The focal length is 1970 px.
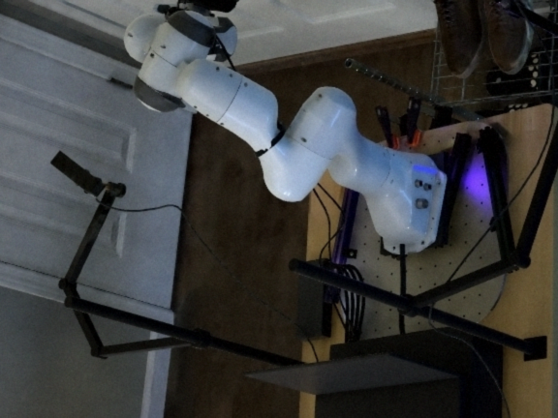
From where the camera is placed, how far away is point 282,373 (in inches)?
157.38

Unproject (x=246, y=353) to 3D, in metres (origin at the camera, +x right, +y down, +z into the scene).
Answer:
(-0.069, 0.309, 4.200)

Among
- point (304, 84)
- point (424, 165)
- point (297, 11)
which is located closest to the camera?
point (424, 165)

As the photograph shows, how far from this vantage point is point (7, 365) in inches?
210.72

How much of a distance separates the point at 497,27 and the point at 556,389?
0.88 meters

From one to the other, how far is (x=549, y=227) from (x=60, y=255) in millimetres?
1894

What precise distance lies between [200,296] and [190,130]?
0.53 m

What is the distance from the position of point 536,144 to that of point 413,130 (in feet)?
1.09

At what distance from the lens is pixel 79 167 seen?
170.04 inches

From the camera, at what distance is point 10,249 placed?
539.8 cm

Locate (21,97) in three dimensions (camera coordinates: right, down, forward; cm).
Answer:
(-71.4, -31.1, 548.1)

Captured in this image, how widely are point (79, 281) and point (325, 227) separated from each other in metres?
1.29

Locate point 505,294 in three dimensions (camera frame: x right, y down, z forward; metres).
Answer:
(0.469, 0.178, 4.079)

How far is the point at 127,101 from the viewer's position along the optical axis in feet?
18.93

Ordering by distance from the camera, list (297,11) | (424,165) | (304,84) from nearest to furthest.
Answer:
(424,165) → (297,11) → (304,84)

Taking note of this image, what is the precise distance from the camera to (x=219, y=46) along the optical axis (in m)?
4.34

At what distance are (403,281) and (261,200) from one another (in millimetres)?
1548

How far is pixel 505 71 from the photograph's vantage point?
4.38 meters

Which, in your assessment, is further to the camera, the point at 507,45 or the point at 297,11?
the point at 297,11

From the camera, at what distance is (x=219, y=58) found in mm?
4395

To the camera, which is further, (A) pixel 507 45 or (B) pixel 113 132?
(B) pixel 113 132

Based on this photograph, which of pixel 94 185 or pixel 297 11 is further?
pixel 297 11

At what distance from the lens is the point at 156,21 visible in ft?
13.41
